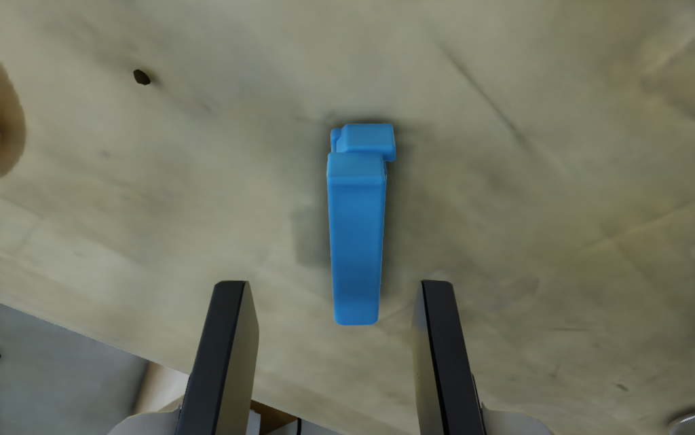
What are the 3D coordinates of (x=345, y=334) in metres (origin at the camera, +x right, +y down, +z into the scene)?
(-0.001, 0.037, 0.147)

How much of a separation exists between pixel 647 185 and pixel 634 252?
0.077 ft

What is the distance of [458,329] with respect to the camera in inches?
3.33

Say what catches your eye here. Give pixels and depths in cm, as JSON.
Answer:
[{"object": "small blue bag clip", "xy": [355, 243], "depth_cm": 10.2}]

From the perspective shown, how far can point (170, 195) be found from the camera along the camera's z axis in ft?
0.35

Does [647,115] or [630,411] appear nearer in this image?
[647,115]

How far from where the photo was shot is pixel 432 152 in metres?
0.10

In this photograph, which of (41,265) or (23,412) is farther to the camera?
(23,412)

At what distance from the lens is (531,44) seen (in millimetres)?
81

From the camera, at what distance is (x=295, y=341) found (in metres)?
0.15

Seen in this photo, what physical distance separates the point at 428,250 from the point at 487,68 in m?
0.05

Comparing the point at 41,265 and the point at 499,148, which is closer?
the point at 499,148

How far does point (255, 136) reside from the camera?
0.311 ft

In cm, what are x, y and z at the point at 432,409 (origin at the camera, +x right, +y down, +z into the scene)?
(1.5, 3.3, 7.9)

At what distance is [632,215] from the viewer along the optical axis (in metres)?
0.11

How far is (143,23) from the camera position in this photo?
7.9 cm

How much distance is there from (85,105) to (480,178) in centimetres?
8.3

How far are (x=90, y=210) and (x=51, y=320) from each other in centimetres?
5.5
